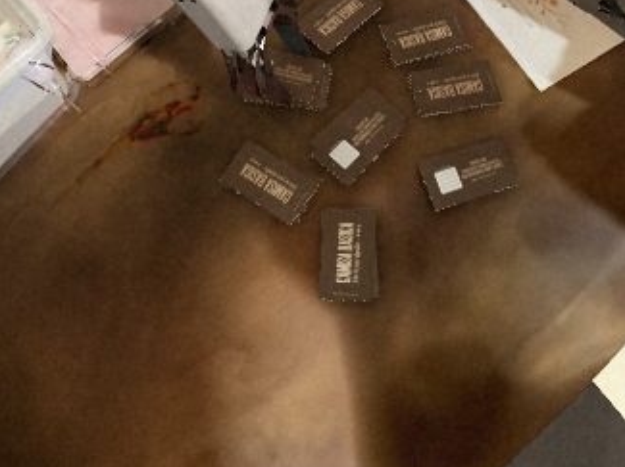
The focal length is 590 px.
How far apart, point to point, are the dark brown tag near 331,24 and the spot at pixel 320,289? Tell me briefly. Answer: Looks like 0.283 m.
i need the depth for the spot at pixel 327,52
Answer in a sentence. Answer: It's about 0.601 m away.
Compare the spot at pixel 612,423 with the spot at pixel 356,100: which one is closer to the camera? Tell me briefly. Answer: The spot at pixel 356,100, it seems.
